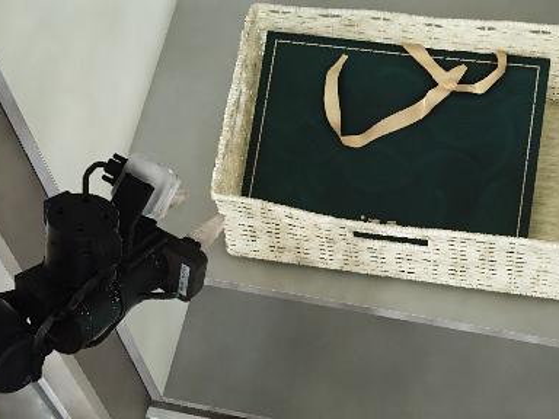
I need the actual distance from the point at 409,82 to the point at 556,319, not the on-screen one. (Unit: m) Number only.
0.30
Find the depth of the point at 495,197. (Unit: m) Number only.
1.55
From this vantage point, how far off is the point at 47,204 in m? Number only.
1.15
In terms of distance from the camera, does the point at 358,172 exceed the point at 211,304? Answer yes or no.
no
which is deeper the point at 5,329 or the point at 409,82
point at 409,82
